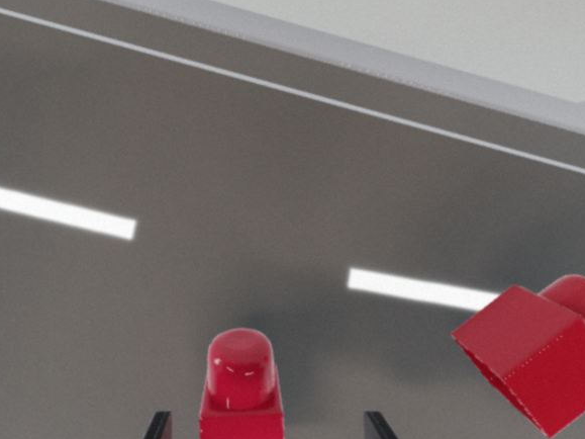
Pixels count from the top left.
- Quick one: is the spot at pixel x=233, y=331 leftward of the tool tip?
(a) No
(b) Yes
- b
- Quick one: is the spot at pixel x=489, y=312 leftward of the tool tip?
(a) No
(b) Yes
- a
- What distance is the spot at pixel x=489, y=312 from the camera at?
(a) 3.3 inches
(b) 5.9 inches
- b
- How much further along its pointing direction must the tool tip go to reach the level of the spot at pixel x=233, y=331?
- 0.3 inches
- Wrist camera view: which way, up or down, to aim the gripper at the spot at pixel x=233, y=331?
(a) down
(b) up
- b
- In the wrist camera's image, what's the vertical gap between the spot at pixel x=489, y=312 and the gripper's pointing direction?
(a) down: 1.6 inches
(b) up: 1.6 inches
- b
